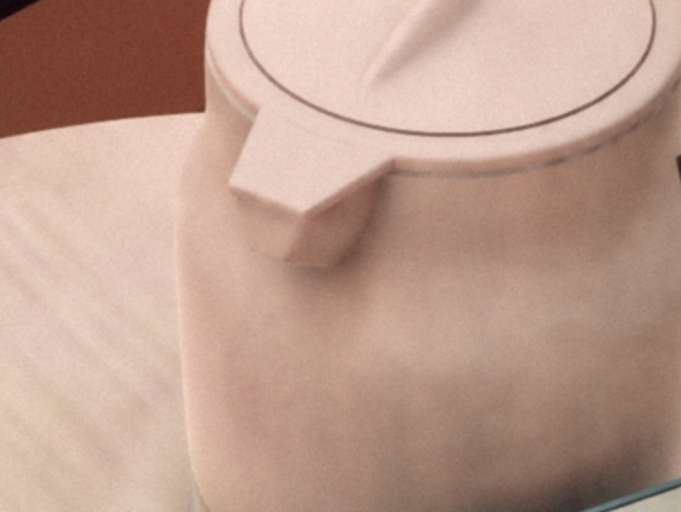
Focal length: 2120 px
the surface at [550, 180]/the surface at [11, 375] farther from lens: The surface at [11, 375]
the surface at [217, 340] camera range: 52.5 centimetres
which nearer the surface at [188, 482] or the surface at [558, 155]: The surface at [558, 155]
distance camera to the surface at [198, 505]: 59.1 centimetres
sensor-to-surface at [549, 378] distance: 49.9 centimetres
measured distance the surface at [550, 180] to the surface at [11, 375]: 26.4 centimetres
